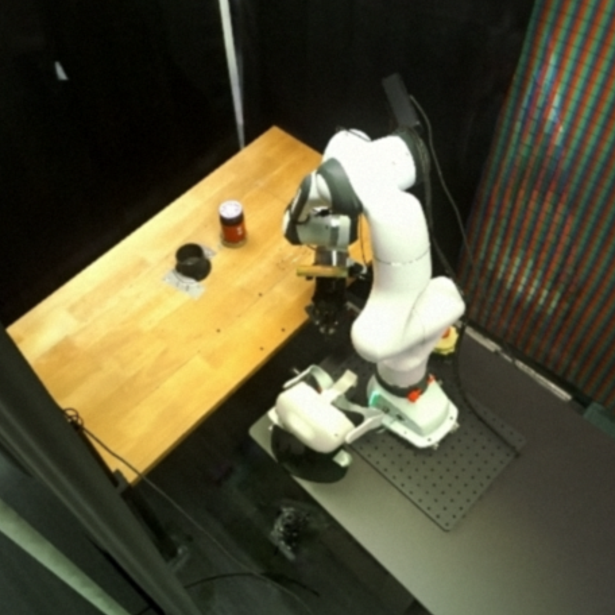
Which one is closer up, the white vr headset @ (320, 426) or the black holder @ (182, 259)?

I'd say the white vr headset.

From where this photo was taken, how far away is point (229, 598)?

The camera is 2.32 m from point (229, 598).

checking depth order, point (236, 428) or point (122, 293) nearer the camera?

Point (122, 293) is in front.

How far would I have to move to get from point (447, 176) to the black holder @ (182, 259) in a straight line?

I get 0.84 m.

